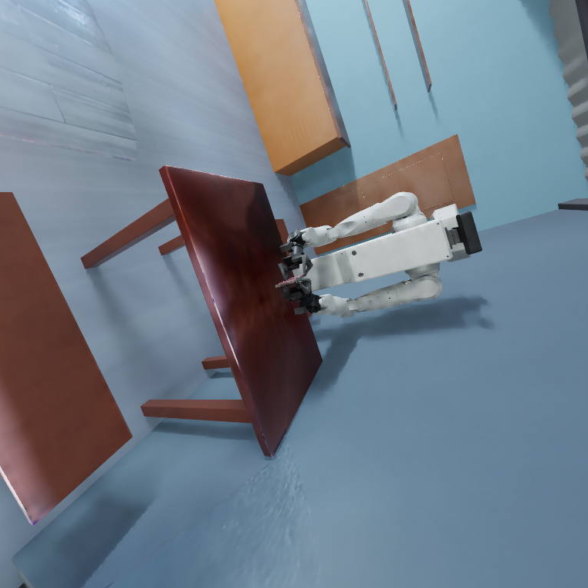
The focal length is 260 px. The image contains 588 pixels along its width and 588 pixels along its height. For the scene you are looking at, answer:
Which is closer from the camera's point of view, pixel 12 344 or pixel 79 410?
pixel 12 344

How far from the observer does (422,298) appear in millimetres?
1386

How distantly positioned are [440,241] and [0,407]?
5.205 ft

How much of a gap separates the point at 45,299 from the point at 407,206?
1.48 meters

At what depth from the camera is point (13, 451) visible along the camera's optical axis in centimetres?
53.8

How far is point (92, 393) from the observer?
0.70 metres

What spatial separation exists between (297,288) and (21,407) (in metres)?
0.94

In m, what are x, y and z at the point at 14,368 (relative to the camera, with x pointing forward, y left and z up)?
(0.562, 0.697, -0.187)

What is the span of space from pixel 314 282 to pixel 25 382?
130.2 centimetres

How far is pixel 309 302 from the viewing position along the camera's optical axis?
44.87 inches

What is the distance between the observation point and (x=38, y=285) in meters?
0.63

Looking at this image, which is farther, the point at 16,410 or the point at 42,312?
the point at 42,312

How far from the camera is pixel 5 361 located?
1.800ft

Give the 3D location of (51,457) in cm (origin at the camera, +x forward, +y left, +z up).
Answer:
(59.8, 62.0, -42.0)

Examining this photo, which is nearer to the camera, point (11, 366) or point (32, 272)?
point (11, 366)

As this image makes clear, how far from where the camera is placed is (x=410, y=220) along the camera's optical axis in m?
1.30

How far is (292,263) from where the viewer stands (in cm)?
115.6

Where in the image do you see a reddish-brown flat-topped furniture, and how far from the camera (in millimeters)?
[52,382], 624 millimeters
